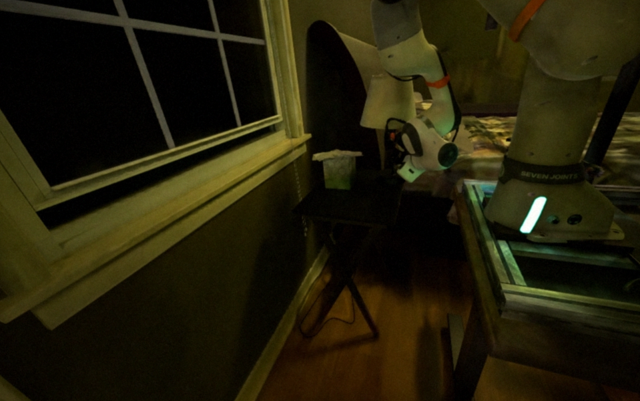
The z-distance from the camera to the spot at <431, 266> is 149.1 cm.
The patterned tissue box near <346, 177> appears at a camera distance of 99.7 cm.
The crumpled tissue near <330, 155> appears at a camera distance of 99.5 cm.
